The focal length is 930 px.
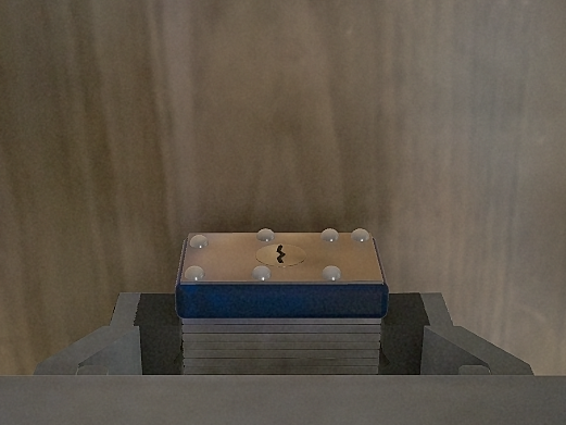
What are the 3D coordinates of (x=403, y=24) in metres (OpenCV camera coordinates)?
(0.027, -0.043, 0.212)

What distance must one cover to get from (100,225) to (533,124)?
4.24 inches

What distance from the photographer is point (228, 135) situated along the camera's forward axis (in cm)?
22.1

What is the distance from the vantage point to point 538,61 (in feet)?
0.710

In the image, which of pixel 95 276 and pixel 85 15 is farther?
pixel 95 276

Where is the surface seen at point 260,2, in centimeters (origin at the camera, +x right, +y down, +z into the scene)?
(-0.5, -4.7, 20.9)

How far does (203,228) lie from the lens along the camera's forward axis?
9.09 inches

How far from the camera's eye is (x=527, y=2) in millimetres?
211

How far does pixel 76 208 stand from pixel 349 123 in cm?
7.0

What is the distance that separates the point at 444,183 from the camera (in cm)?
22.8

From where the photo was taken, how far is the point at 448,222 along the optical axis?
9.13 inches

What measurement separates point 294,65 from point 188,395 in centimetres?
9.1

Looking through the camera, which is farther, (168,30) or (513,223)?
(513,223)

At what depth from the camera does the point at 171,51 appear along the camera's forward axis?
0.213m

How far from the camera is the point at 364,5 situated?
0.210 meters

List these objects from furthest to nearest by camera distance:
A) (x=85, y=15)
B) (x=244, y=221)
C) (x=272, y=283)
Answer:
(x=244, y=221), (x=85, y=15), (x=272, y=283)

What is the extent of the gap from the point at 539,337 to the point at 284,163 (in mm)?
83

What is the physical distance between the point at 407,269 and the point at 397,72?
0.168ft

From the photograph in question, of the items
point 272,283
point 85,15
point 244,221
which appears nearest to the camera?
point 272,283

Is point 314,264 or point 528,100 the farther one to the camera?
point 528,100

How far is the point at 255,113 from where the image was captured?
21.9cm

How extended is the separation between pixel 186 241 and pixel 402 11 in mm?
71

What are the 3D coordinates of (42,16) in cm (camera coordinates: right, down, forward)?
(-5.4, -4.4, 20.9)
